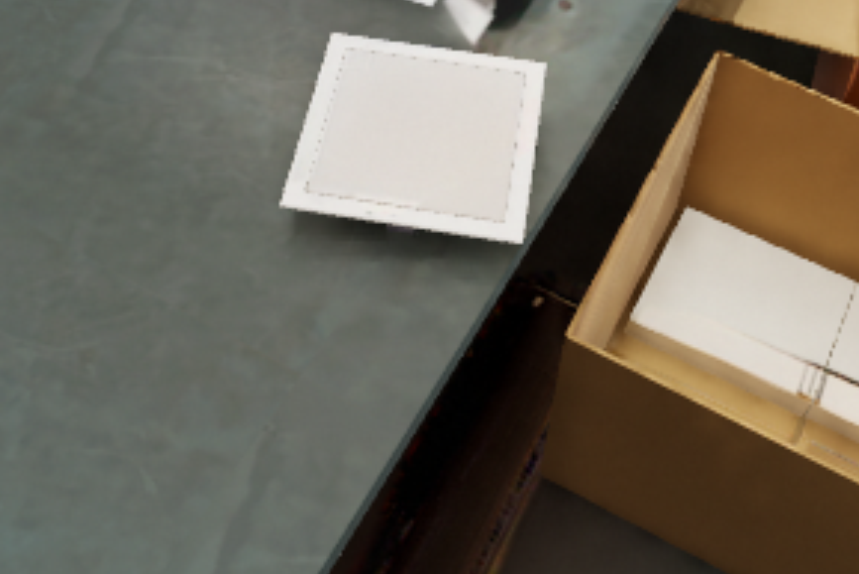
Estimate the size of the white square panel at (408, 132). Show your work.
Real size ≈ 12.0 cm
Opposite edges: (327, 120), (514, 148)
Size in the image = √((514 - 327)² + (148 - 120)²) = 189 px
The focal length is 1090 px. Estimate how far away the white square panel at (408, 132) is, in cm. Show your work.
Depth = focal length × real size / size in the image = 1090 × 12.0 / 189 = 69.2 cm
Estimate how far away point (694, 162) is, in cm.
120.4
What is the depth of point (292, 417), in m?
0.606
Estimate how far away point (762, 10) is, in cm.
110.9
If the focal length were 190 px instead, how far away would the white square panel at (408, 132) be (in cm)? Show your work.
Depth = focal length × real size / size in the image = 190 × 12.0 / 189 = 12.1 cm
